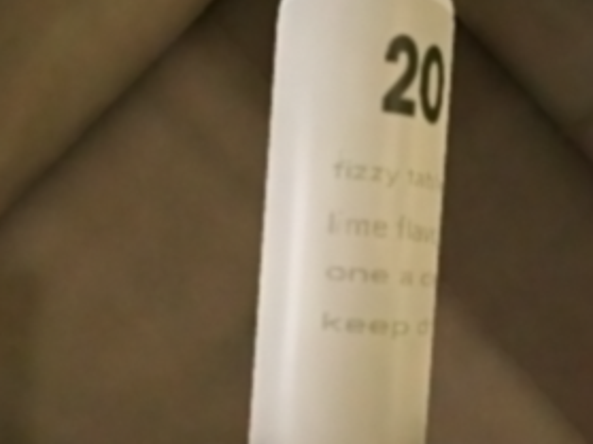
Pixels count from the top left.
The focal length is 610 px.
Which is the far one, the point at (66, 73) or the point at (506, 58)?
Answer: The point at (506, 58)
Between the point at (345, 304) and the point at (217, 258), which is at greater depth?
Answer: The point at (217, 258)
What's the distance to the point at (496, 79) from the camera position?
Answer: ~23.6 centimetres
